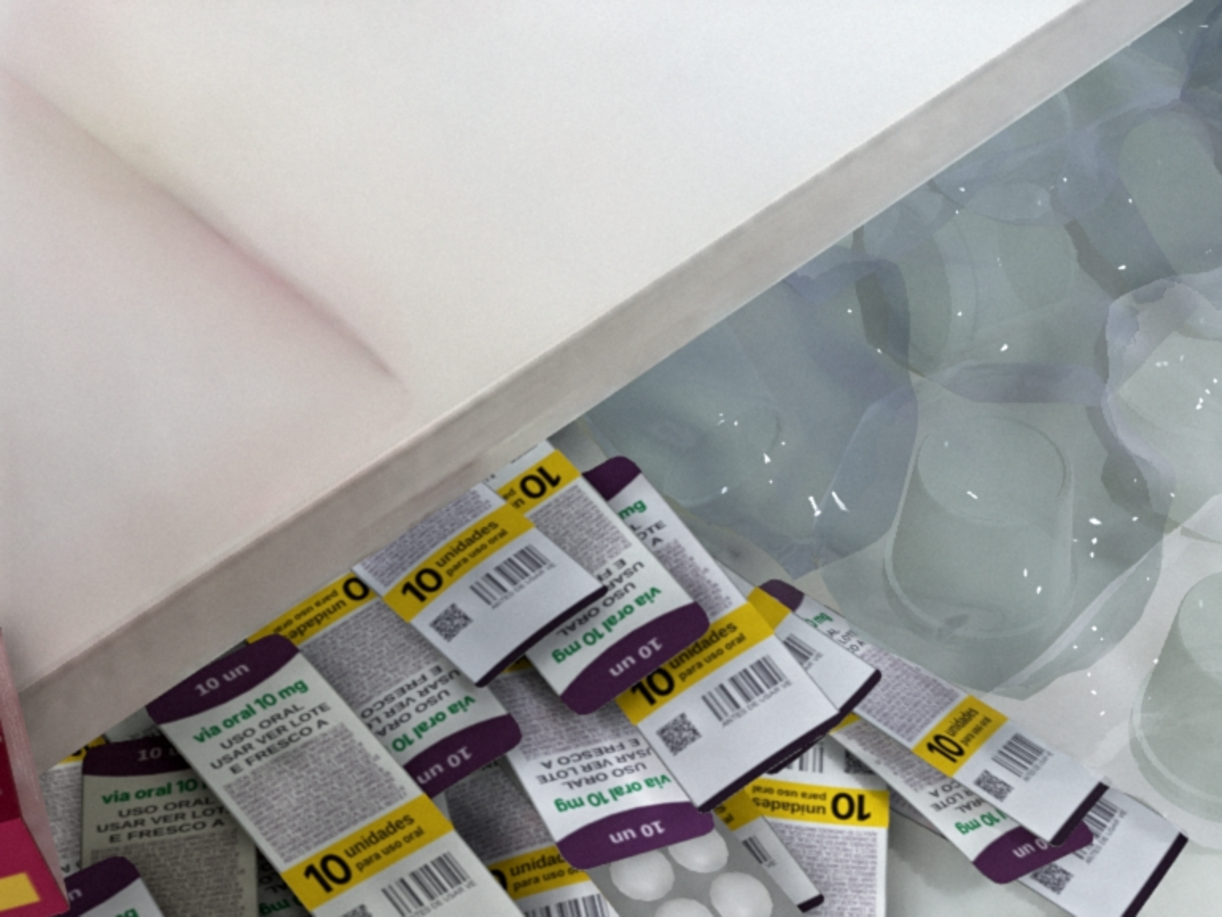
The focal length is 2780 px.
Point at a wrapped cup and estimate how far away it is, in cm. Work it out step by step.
Pixel: (1000, 306)
Edges: (877, 256), (1166, 289)
Size in pixels = √((1166 − 877)² + (289 − 256)²) = 291 px
True size ≈ 7.7 cm
Depth = focal length × true size / size in pixels = 2780 × 7.7 / 291 = 73.6 cm
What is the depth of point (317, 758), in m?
0.658
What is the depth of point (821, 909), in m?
0.678
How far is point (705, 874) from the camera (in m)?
0.658
